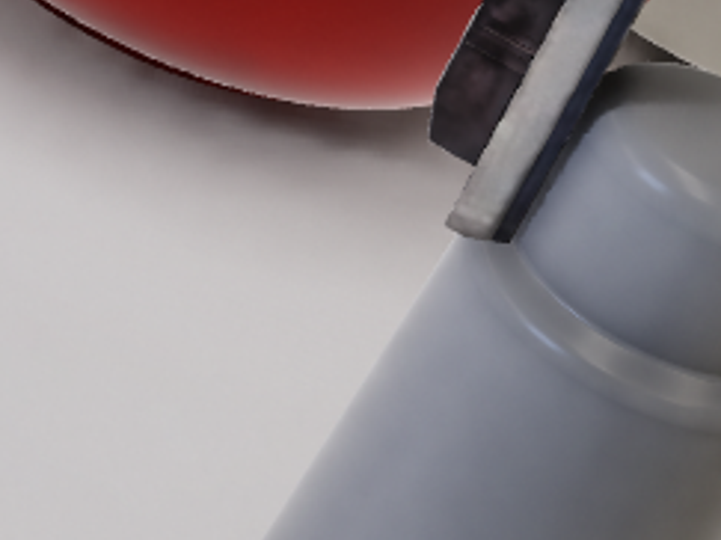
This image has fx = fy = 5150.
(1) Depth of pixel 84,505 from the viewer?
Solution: About 66.9 cm.
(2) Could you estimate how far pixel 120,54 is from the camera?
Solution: About 77.2 cm.
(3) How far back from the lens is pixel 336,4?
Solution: About 73.5 cm.
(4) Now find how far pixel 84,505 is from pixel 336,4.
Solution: About 10.1 cm.
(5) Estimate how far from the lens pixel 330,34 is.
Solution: About 74.2 cm.
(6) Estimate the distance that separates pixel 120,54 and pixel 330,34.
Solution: About 4.4 cm.
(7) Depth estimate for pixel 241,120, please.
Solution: About 77.2 cm.
